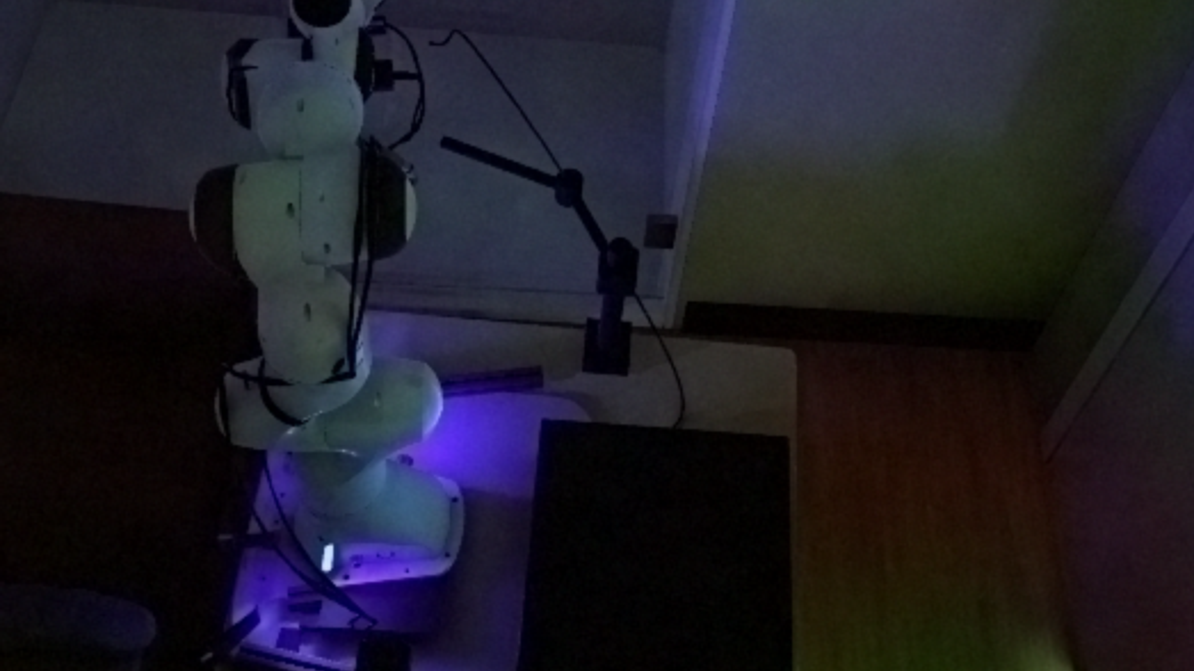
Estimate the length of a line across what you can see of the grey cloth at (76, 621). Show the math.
Actual size ~ 8.2 cm
Endpoints: (75, 652), (78, 588)
Size in the image = sqrt((78 - 75)**2 + (652 - 588)**2) = 64 px
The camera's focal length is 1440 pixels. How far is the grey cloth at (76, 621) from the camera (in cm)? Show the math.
Distance = focal length * actual size / size in the image = 1440 * 8.2 / 64 = 184.5 cm
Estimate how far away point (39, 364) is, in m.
2.38
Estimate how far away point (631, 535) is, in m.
1.95
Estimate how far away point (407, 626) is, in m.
1.88
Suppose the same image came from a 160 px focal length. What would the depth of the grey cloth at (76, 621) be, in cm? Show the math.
Distance = focal length * actual size / size in the image = 160 * 8.2 / 64 = 20.5 cm
